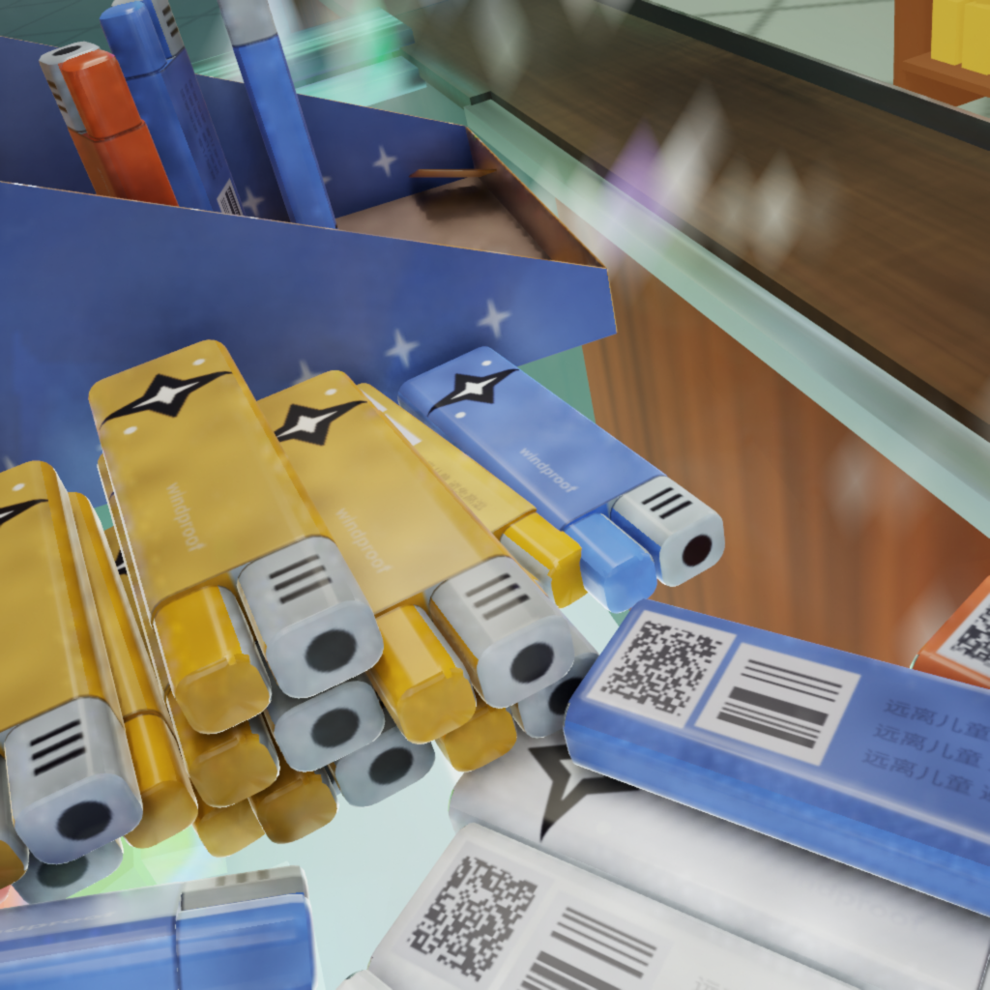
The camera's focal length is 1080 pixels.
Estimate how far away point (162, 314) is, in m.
0.23
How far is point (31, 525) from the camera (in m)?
0.17
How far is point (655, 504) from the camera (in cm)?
18.6
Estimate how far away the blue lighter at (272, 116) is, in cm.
28.8
